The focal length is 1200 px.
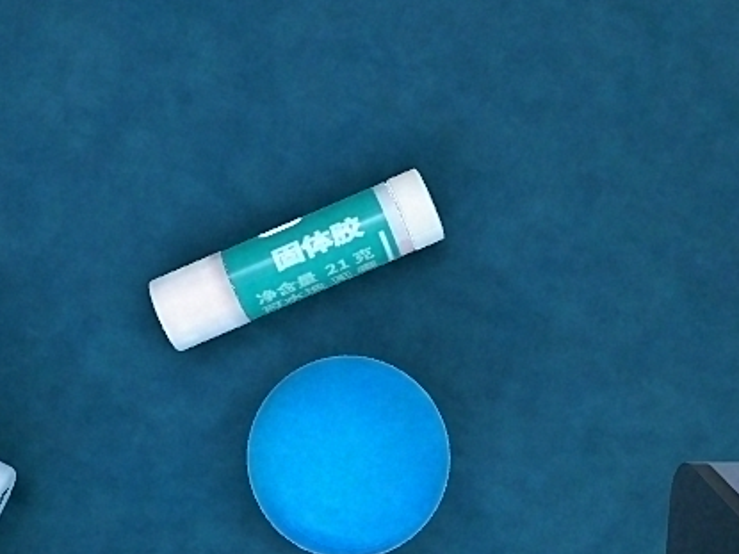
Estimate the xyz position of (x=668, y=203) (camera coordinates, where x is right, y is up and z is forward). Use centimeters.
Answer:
(10.0, 2.4, 40.9)

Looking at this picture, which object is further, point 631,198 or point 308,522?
point 631,198

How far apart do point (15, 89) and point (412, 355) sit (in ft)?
0.526

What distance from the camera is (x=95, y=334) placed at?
1.330 ft

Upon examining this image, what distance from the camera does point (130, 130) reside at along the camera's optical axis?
1.312 feet

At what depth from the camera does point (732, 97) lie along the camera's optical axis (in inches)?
16.03

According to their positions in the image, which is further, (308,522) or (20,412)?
(20,412)

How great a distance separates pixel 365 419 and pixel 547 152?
11.6 centimetres

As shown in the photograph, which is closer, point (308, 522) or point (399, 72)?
point (308, 522)

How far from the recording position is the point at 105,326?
0.405 metres

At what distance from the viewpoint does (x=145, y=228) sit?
1.322 feet

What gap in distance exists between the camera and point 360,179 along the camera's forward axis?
404 millimetres

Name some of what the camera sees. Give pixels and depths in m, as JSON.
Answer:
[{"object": "glue stick", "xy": [282, 266], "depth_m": 0.381}, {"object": "blue ball", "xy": [357, 485], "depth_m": 0.348}]

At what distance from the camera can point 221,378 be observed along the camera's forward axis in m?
0.408

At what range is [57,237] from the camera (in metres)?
0.402

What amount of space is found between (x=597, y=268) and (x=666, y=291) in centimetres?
2.5

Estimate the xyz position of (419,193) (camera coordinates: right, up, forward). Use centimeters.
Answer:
(1.6, 2.6, 38.1)
